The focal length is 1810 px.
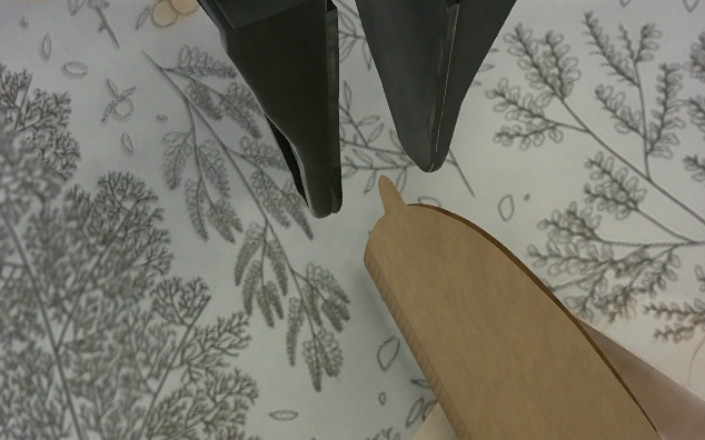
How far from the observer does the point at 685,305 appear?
45.9cm

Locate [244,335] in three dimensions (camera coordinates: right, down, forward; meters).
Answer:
(-0.029, 0.031, 0.482)

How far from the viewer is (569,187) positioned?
47.5cm

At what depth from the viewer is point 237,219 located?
0.49 meters

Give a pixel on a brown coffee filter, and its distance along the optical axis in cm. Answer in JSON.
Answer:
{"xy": [446, 282], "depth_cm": 42.0}

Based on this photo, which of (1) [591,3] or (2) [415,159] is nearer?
(2) [415,159]

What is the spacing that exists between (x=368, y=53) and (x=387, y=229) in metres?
0.07

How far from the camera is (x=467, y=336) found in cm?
42.0

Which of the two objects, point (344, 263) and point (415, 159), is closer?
point (415, 159)

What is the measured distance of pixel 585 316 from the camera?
463mm

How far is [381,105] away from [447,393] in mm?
87

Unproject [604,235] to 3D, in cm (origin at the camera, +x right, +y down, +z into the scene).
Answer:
(6.5, 0.4, 46.9)

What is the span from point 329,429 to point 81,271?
0.09 meters

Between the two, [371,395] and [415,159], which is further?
[371,395]

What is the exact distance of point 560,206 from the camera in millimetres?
474

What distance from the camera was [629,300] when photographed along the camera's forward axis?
0.46 metres

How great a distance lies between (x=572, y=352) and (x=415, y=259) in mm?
79

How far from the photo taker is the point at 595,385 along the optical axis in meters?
0.36
